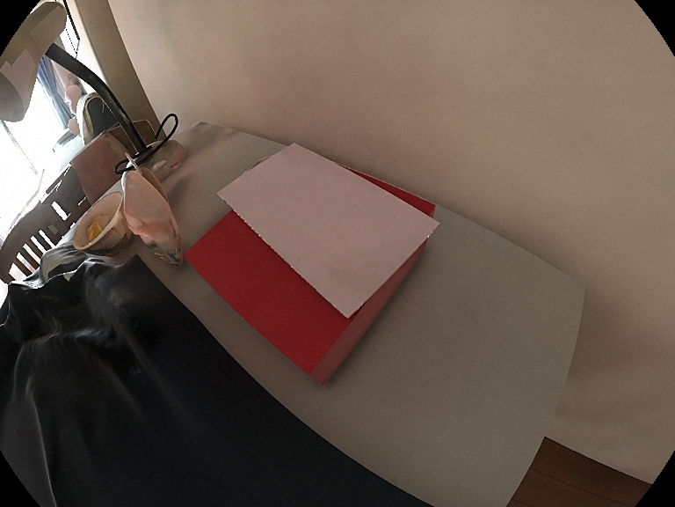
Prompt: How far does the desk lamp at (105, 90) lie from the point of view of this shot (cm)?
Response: 25.2

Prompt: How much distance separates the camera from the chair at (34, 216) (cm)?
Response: 46.0

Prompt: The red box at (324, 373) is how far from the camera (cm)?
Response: 17.1

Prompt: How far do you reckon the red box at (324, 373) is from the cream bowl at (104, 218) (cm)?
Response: 37.1

